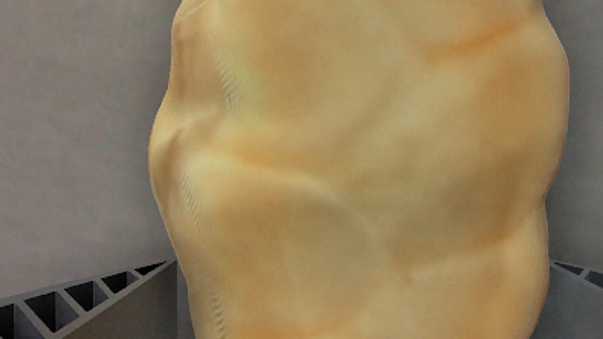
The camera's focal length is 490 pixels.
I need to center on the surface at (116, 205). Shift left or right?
Hmm, left.

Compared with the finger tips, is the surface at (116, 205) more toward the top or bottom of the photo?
The surface at (116, 205) is closer to the top edge than the finger tips.

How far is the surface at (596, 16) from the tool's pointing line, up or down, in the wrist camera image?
Around 0.071 m up, I think.

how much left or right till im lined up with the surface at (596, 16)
Something like 0.058 m to the right.

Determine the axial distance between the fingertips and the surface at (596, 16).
About 0.006 m along the axis.

